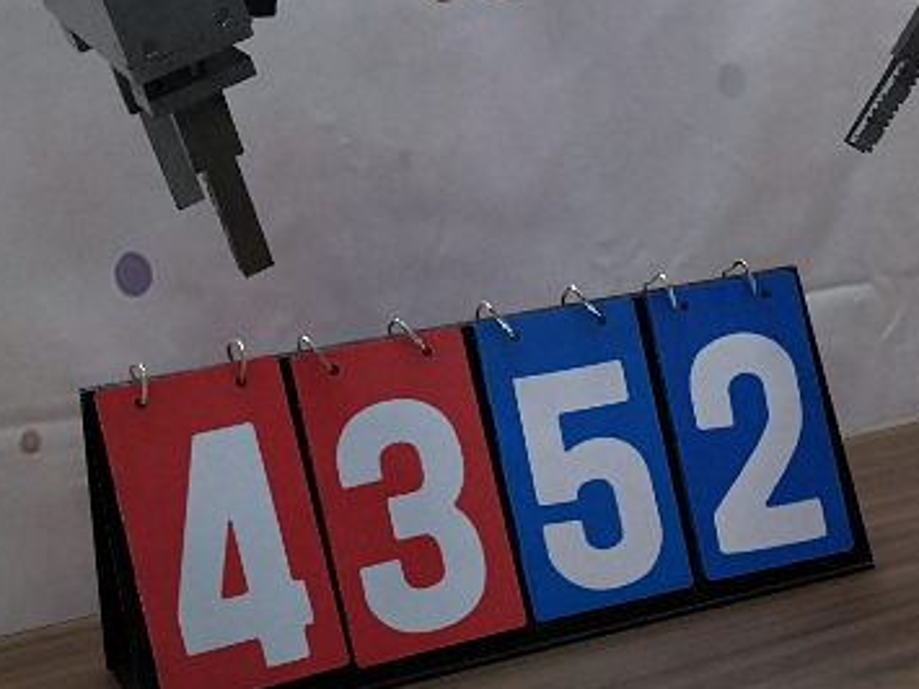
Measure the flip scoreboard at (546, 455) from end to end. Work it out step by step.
Physical span ~ 36.2 cm
Opposite edges: (96, 568), (827, 385)
Span in the image = sqrt((827 - 96)**2 + (568 - 385)**2) = 754 px
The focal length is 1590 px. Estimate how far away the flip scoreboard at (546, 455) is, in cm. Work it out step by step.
Depth = focal length * physical span / span in the image = 1590 * 36.2 / 754 = 76.3 cm
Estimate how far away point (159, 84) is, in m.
0.514
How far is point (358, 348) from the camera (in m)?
0.706
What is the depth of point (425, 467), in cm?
70.7
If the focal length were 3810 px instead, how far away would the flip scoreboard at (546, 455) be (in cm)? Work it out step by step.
Depth = focal length * physical span / span in the image = 3810 * 36.2 / 754 = 182.9 cm
